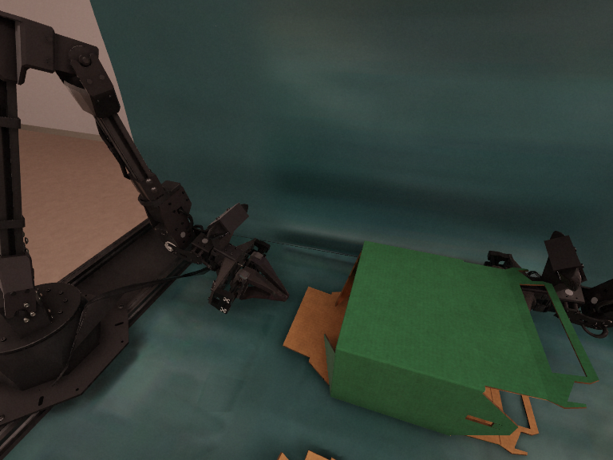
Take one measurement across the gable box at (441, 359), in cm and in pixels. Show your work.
Real size ≈ 24.5 cm
Opposite edges: (420, 426), (472, 263)
Apparent size = sqrt((472 - 420)^2 + (426 - 263)^2) = 171 px
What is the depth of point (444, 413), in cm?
36.3
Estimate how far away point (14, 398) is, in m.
0.396
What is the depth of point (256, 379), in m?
0.449
